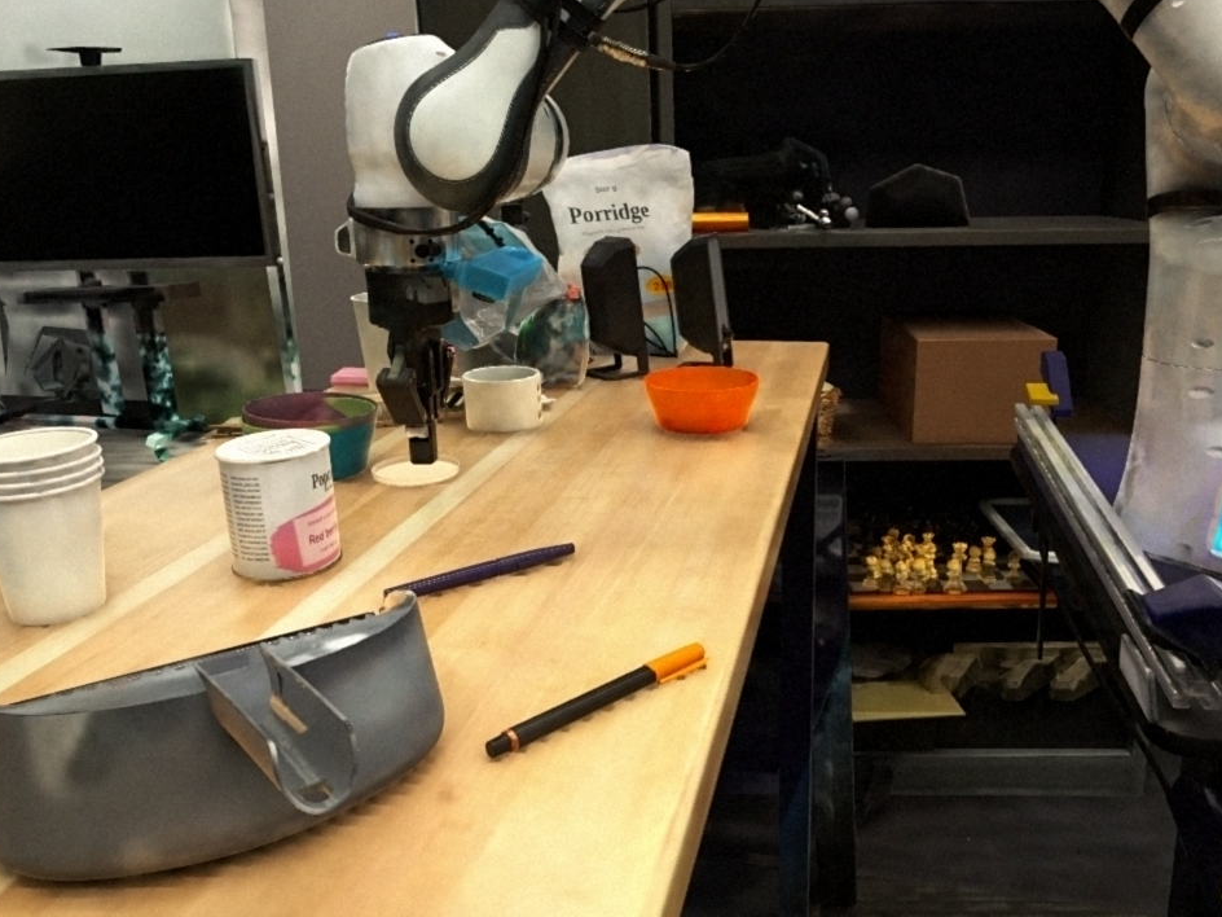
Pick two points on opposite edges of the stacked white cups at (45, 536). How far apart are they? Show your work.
Real size: about 12.9 cm
Opposite edges: (22, 431), (65, 621)
Size in the image = sqrt((65 - 22)^2 + (621 - 431)^2) = 195 px
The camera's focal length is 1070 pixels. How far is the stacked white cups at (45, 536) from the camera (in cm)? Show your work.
Depth = focal length * real size / size in the image = 1070 * 12.9 / 195 = 70.8 cm
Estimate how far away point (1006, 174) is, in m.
2.228
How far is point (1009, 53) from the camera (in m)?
2.166
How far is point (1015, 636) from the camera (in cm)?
236.1
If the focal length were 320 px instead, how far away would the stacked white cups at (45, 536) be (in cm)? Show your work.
Depth = focal length * real size / size in the image = 320 * 12.9 / 195 = 21.2 cm
